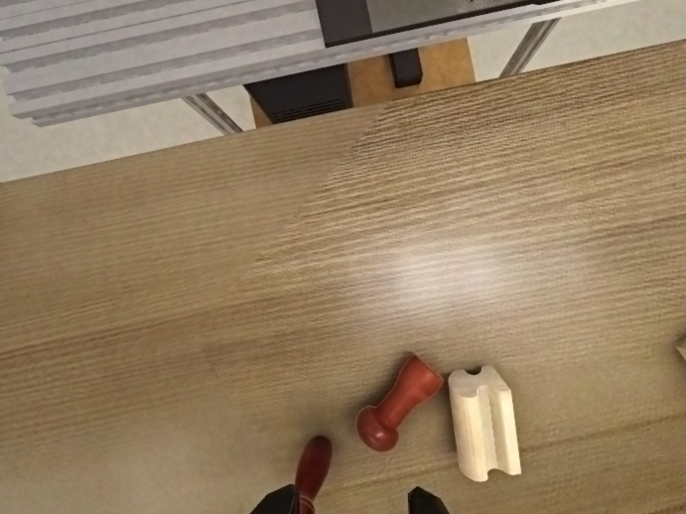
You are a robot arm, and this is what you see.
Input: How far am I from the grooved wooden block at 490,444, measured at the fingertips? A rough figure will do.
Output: Approx. 4 inches.
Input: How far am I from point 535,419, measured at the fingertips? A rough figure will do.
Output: Approx. 6 inches.
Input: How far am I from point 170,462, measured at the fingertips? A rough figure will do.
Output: Approx. 6 inches.
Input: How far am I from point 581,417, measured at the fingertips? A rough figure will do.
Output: Approx. 6 inches.
